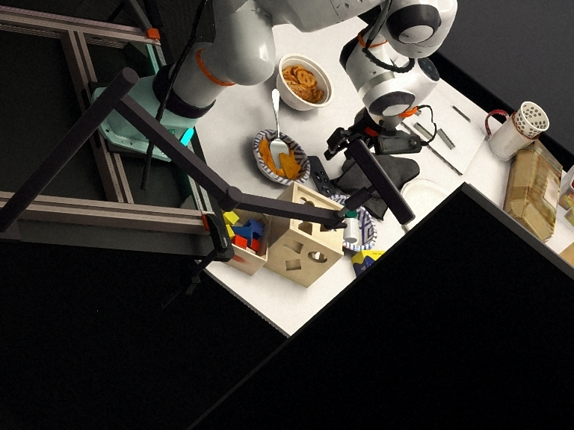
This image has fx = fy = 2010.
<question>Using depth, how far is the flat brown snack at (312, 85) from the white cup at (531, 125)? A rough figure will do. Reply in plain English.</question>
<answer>The direct distance between the flat brown snack at (312, 85) and the white cup at (531, 125) works out to 59 centimeters.</answer>
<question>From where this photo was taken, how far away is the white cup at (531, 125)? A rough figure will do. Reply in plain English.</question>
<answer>The scene depth at the white cup at (531, 125) is 492 centimeters.</answer>
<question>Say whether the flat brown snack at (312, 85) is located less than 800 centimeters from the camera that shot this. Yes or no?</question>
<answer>Yes.</answer>
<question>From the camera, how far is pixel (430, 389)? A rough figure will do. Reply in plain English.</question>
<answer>The distance between the camera and pixel (430, 389) comes out to 276 centimeters.</answer>
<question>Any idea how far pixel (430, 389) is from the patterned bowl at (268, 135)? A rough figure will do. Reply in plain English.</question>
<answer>The actual distance between pixel (430, 389) and the patterned bowl at (268, 135) is close to 182 centimeters.</answer>
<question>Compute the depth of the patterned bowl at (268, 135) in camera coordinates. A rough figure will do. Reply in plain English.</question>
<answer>The z-distance from the camera to the patterned bowl at (268, 135) is 452 centimeters.</answer>
